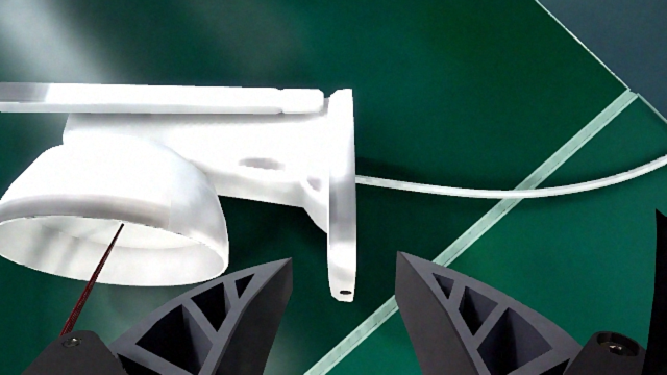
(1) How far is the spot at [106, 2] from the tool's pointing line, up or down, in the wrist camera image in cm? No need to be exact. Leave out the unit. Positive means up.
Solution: 9
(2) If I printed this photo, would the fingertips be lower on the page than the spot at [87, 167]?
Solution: yes
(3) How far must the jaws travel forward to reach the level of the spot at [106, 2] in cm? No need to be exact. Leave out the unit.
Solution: 16
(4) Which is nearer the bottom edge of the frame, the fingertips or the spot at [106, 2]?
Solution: the fingertips
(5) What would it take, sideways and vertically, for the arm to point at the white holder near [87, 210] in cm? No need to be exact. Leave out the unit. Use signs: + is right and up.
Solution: [-8, 1]
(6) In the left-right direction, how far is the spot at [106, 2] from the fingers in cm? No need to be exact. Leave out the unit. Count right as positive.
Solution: -13
